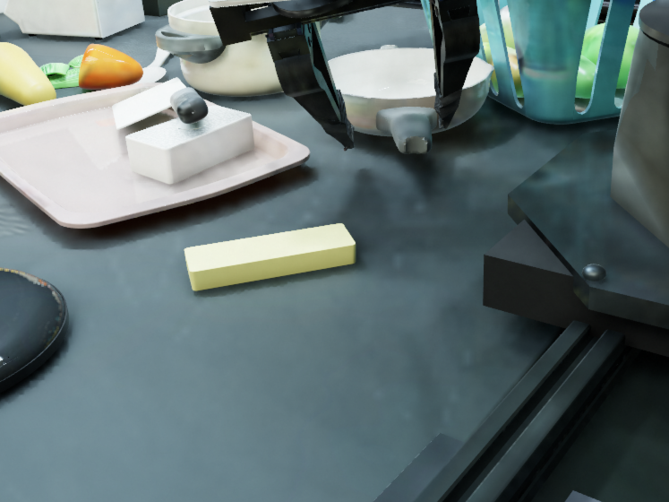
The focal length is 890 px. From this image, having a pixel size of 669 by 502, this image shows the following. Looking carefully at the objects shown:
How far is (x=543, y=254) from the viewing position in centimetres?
33.2

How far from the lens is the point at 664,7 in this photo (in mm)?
345

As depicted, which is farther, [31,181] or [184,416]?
[31,181]

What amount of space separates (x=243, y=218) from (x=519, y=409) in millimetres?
225

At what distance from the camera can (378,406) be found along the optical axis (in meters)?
0.315

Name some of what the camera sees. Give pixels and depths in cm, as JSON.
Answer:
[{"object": "white rectangular block", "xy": [186, 144], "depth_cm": 50.4}]

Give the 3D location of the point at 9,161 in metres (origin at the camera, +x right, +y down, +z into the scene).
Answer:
(-0.197, -0.054, 0.553)

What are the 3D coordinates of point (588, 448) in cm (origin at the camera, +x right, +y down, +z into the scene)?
(8.4, 6.5, 28.9)

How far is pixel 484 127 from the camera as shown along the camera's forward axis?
1.870ft

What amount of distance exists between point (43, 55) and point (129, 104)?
0.233 meters

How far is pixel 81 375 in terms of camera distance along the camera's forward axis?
345 millimetres

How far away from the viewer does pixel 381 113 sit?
0.528 m

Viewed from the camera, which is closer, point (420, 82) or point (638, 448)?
point (638, 448)

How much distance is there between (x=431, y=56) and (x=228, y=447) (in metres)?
0.394

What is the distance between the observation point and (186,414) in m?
0.318

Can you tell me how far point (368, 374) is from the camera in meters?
0.333

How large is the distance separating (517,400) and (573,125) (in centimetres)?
32.5
